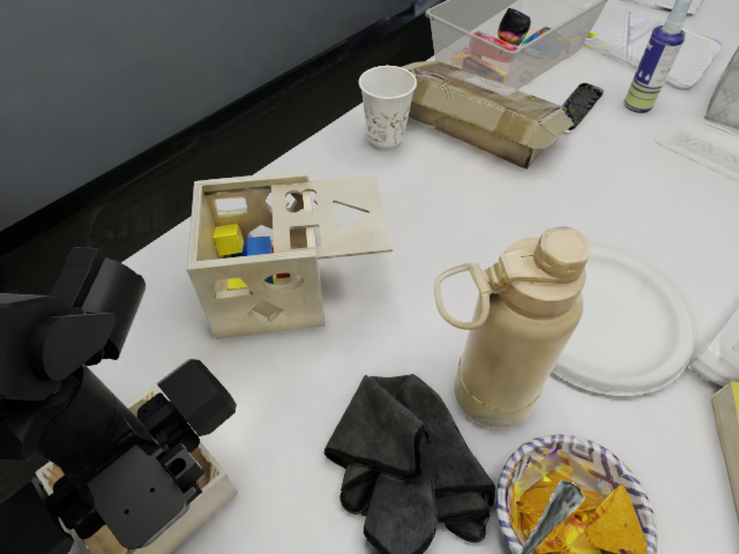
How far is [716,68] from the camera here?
3.499 feet

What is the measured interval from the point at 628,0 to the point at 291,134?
4.219 ft

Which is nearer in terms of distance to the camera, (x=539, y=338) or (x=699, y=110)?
(x=539, y=338)

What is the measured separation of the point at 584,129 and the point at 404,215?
0.38m

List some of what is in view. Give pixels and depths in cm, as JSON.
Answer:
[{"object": "wooden shape sorter", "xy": [265, 316], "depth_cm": 67.4}, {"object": "brown cardboard package", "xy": [521, 113], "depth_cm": 83.7}, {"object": "beige water bottle", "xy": [513, 375], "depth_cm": 51.2}, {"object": "black cloth", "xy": [412, 463], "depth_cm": 53.6}]

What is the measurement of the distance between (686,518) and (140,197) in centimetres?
186.1

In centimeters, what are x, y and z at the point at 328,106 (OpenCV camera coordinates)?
(-17.1, -71.3, 226.4)

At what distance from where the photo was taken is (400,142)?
2.969 ft

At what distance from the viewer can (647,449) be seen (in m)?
0.60

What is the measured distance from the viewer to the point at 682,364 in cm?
64.4

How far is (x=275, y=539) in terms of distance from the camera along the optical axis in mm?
539

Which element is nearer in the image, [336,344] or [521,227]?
[336,344]

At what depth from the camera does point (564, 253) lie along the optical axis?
42.7 cm

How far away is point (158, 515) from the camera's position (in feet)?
1.21

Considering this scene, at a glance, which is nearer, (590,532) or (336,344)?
(590,532)

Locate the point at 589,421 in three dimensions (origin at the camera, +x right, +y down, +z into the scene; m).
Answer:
(0.250, 0.164, 0.616)

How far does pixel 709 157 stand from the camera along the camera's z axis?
2.951ft

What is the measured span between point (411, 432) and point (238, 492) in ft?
0.64
